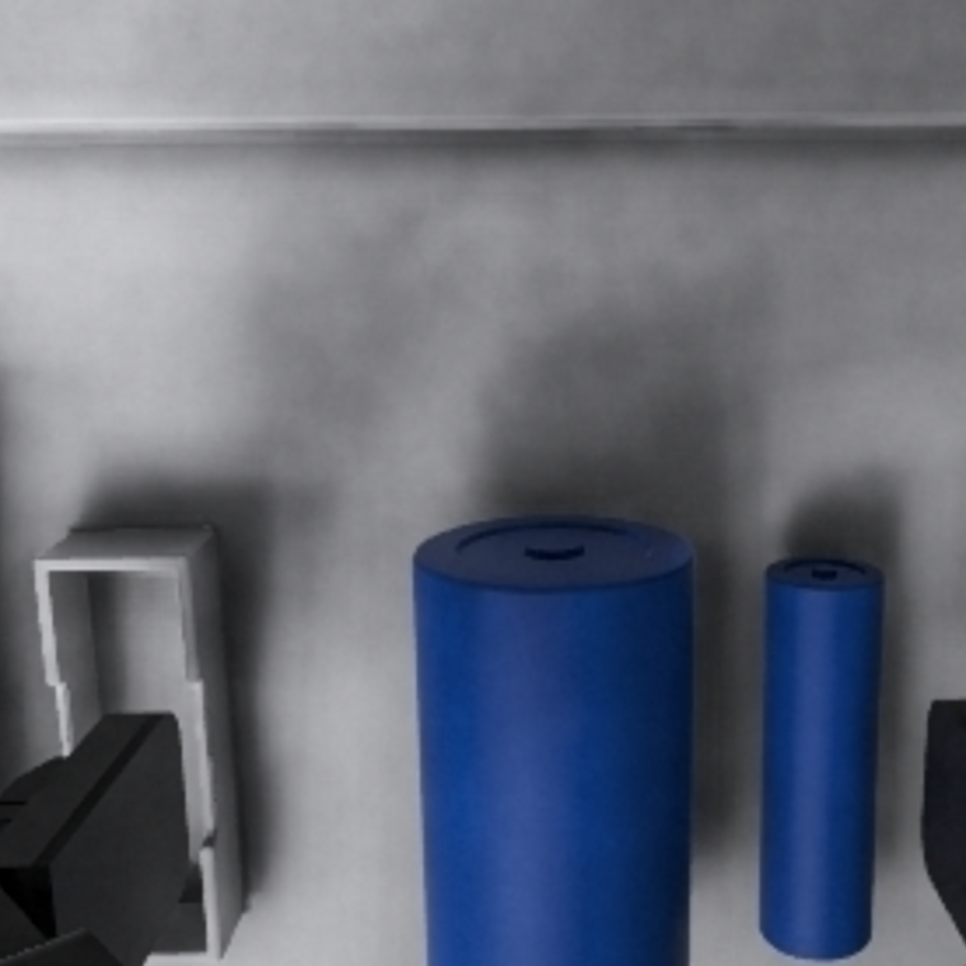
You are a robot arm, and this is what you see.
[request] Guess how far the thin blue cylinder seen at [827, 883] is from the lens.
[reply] 16.1 cm
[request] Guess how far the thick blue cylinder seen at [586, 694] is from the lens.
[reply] 13.6 cm
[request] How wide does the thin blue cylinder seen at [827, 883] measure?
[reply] 1.5 cm
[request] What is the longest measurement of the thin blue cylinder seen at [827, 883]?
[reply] 5.2 cm
